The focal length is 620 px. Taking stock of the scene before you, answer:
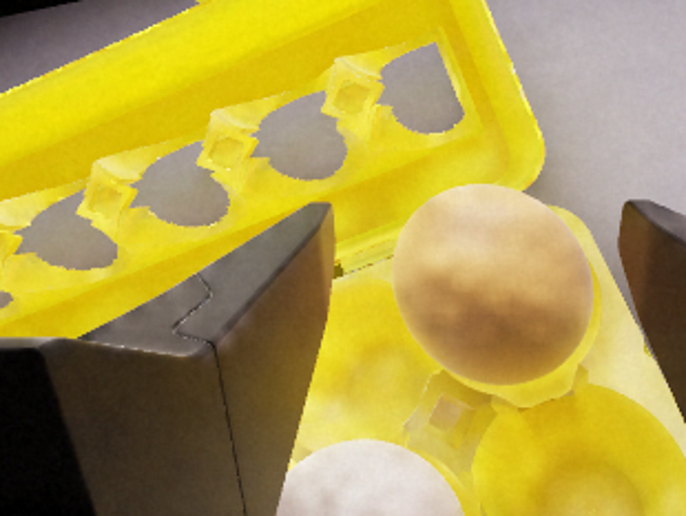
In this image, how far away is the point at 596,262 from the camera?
0.146 meters

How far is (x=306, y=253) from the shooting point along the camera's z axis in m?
0.092

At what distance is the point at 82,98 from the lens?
22.0 centimetres

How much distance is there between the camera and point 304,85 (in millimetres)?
211

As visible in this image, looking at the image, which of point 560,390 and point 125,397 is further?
point 560,390

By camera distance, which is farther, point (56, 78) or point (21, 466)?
point (56, 78)

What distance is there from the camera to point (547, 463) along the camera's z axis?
0.501ft

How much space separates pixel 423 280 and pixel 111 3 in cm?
33.6

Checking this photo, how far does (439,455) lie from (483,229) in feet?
0.179

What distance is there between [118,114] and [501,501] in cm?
18.3

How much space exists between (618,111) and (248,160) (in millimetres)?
121

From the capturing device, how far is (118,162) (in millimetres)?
212

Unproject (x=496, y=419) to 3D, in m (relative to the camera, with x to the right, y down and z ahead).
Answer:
(0.036, 0.034, 0.141)

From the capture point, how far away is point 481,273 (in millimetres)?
117

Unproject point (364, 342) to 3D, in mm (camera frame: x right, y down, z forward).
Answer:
(8, 22, 188)

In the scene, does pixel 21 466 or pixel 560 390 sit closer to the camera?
pixel 21 466

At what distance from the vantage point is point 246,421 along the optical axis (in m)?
0.076
